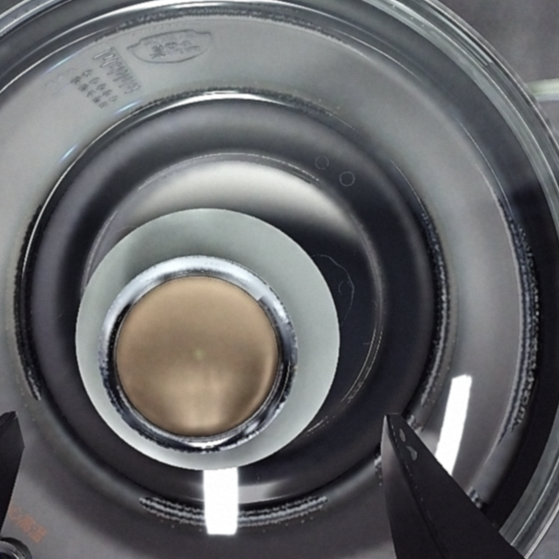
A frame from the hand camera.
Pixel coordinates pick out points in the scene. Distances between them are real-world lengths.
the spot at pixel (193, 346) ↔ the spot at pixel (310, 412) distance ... 5 cm.
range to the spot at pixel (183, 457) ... 18 cm.
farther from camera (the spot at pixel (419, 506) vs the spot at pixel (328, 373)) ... The spot at pixel (328, 373).
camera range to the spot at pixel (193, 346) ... 15 cm.
